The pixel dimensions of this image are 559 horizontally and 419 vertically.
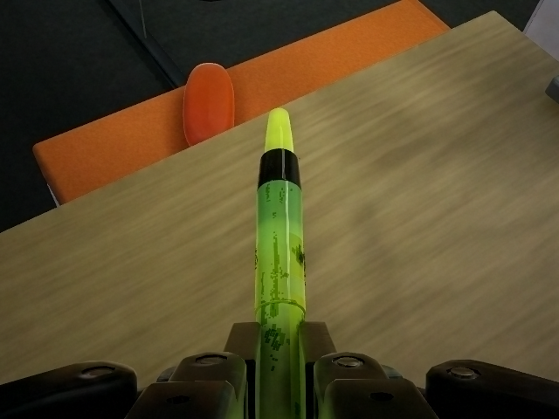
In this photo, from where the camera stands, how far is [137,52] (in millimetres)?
1290

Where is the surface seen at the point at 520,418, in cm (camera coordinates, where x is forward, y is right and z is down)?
(8.3, 3.5, 3.0)

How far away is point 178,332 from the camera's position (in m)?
0.203

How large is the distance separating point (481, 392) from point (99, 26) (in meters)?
1.392

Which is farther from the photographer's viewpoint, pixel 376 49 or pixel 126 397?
pixel 376 49

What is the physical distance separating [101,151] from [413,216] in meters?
0.276

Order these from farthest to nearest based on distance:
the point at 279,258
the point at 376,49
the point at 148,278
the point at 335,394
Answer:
the point at 376,49, the point at 148,278, the point at 279,258, the point at 335,394

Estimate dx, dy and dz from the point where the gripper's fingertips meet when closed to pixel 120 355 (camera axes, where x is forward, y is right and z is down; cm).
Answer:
(5.1, -5.4, 1.2)

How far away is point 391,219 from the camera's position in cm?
23.7

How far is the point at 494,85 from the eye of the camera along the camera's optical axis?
0.286 m

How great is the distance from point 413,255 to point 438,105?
8.6 centimetres

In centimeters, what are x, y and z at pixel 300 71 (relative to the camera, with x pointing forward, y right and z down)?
(50.0, 1.8, -12.0)

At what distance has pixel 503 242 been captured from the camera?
0.772ft

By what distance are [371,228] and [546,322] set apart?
0.243 ft

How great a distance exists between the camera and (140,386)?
19.2 cm

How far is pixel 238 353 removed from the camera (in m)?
0.116

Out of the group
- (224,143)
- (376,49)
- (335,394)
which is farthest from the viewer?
(376,49)

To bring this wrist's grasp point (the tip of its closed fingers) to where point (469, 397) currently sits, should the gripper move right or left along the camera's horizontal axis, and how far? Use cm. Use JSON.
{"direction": "right", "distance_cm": 2.9}

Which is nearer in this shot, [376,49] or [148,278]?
[148,278]

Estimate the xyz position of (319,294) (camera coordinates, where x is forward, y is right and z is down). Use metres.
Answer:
(0.216, 0.015, 0.032)

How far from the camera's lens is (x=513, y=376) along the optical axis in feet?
0.302

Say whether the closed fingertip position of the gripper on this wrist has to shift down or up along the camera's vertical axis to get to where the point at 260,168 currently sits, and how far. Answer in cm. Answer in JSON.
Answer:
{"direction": "up", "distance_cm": 5.0}

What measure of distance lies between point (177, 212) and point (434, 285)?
0.105 meters

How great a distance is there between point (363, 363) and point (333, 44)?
457 millimetres

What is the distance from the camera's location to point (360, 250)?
228mm

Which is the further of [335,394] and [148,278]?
[148,278]

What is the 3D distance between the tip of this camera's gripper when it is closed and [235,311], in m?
0.065
